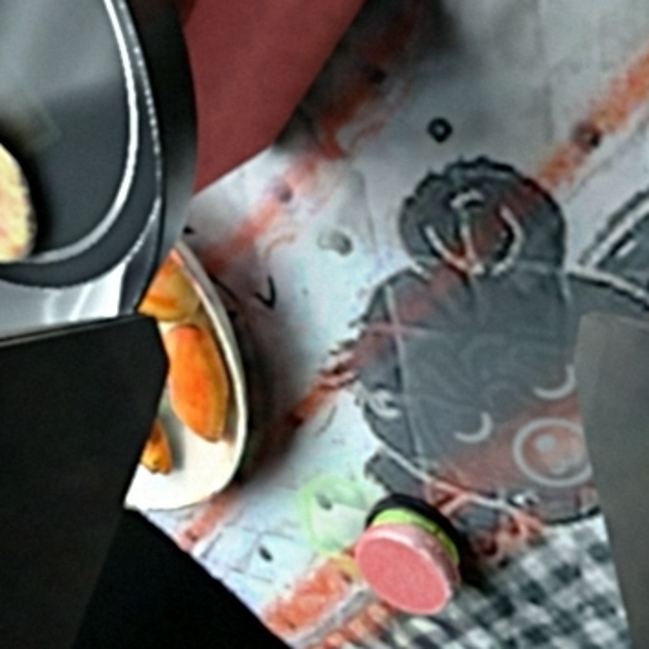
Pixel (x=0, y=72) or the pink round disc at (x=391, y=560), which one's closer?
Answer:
pixel (x=0, y=72)
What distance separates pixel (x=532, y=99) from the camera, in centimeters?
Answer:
24
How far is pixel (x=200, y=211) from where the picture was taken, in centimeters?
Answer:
33
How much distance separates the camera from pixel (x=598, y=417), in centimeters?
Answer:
11
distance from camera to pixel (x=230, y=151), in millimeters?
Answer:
261
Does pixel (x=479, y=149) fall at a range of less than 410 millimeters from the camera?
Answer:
yes
